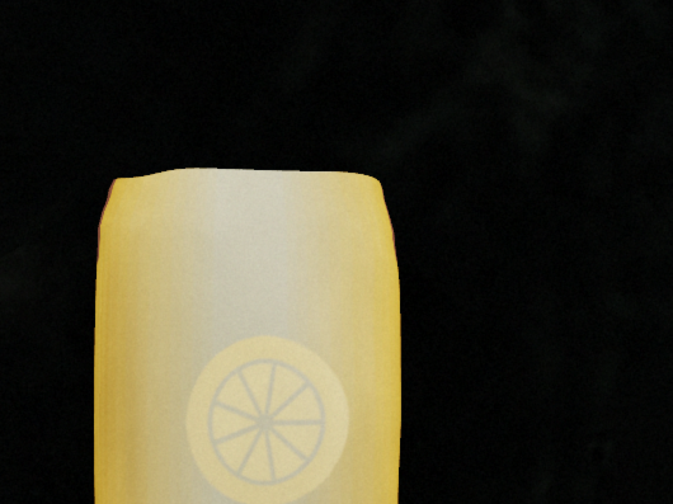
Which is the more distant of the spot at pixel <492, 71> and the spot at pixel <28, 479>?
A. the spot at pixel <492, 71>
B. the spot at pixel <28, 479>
A
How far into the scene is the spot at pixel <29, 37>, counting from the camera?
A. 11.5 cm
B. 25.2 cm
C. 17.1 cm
C
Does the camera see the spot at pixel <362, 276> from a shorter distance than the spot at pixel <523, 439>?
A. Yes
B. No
A
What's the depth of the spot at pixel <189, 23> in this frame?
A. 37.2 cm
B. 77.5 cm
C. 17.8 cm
C
